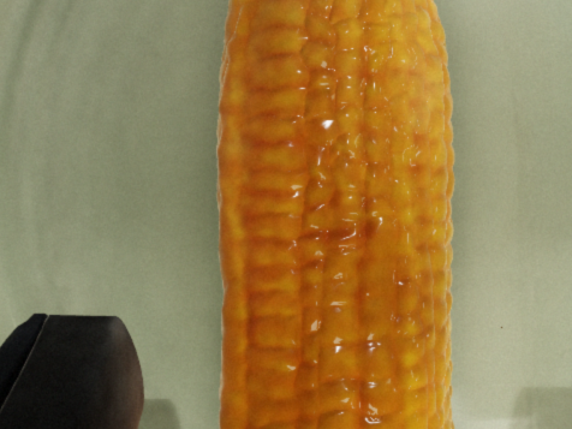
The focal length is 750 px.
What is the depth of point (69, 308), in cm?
15.1
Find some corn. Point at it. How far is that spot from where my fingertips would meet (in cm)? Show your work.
Where the fingertips would meet: at (372, 365), depth: about 10.8 cm
Corn: at (332, 206), depth: about 11.2 cm
Forward = object depth - fingertip depth = 11.2 - 10.8 = 0.4 cm
Right of the fingertips: about -0.6 cm
Down from the fingertips: about -2.3 cm
Distance = sqrt(forward^2 + right^2 + down^2) = sqrt(0.4^2 + (-0.6)^2 + (-2.3)^2) = 2.4 cm
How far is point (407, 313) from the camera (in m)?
0.11
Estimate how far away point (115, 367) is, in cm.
9.4
